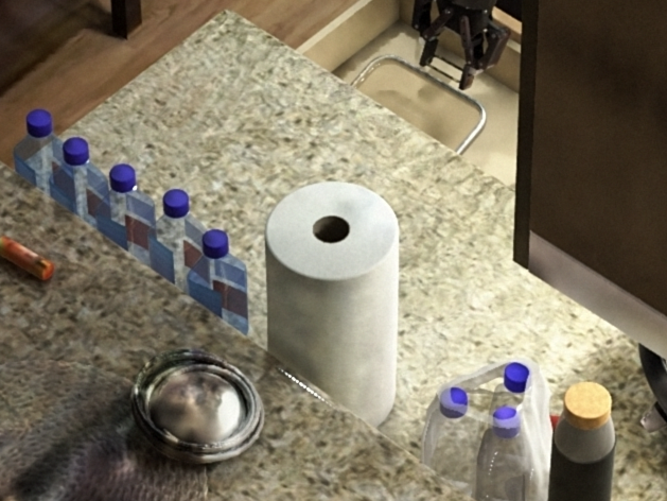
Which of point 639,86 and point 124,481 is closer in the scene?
point 639,86

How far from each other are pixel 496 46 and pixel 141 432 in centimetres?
86.0

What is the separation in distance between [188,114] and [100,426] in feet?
2.027

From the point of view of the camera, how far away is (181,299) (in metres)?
3.867

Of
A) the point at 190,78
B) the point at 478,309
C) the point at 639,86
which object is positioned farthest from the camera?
the point at 190,78

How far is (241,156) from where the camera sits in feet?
13.710

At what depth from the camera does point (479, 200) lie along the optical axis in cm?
412.8

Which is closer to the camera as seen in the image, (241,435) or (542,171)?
(542,171)

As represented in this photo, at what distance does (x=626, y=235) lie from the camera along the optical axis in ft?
10.225

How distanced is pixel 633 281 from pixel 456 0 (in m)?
1.210

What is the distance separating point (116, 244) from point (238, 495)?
40.2 cm

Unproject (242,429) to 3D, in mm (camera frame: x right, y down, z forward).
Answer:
(-101, 198, 3700)

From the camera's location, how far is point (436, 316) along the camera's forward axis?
4002 mm

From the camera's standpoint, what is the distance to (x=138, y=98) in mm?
4247

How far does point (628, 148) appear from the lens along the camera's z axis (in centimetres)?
303.5

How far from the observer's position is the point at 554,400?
12.847 feet

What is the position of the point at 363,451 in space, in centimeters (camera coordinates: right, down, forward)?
(3.3, 22.3, 371.8)
